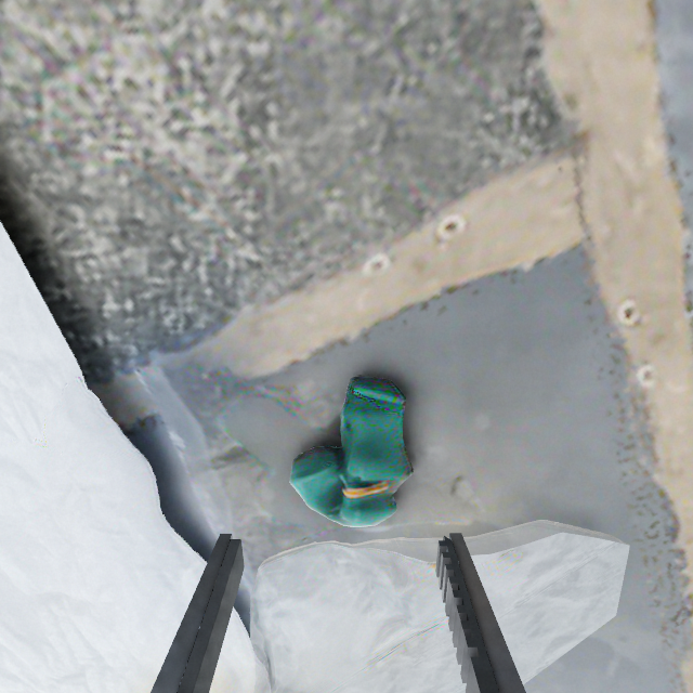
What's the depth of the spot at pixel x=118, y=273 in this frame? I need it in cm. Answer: 13.5 centimetres.
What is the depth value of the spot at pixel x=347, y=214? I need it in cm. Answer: 12.8 centimetres.
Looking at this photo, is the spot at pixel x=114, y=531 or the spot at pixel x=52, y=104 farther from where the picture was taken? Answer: The spot at pixel x=114, y=531.
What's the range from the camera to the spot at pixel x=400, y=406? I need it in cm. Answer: 14.3 centimetres.
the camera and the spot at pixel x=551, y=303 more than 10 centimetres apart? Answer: Yes.
